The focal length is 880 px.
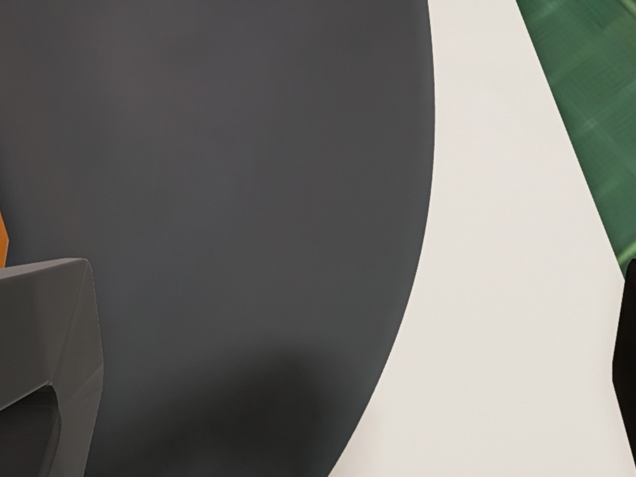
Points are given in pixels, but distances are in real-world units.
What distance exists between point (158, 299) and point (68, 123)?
3.5cm

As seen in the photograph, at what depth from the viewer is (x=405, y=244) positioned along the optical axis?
0.14 m

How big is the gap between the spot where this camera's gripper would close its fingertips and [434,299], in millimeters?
47

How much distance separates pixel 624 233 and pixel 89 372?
0.292ft

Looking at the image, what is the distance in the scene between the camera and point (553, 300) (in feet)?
0.44

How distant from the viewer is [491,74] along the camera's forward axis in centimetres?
14.3

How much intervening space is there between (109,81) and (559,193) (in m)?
0.08

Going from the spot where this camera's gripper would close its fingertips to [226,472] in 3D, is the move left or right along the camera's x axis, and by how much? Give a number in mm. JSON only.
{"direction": "left", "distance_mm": 18}

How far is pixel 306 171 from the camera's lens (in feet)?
0.47

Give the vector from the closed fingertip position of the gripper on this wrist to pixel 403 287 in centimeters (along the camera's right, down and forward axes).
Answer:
(0.9, 0.0, 4.6)

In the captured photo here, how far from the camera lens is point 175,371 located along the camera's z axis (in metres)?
0.14

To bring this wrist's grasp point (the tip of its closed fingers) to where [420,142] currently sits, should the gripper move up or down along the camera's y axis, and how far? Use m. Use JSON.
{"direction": "up", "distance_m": 0.024}

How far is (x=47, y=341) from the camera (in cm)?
7.4

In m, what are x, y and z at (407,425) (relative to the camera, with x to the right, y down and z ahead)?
(0.013, 0.028, 0.131)

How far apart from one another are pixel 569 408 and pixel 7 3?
0.386ft

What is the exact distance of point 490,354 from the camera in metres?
0.13

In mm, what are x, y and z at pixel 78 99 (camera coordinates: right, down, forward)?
(-41, -24, 151)

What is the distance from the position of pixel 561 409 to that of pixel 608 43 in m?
0.06

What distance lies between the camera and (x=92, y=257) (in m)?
0.14

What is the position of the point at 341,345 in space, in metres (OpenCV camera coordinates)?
(0.004, 0.016, 0.135)

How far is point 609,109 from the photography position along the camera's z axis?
5.67 inches
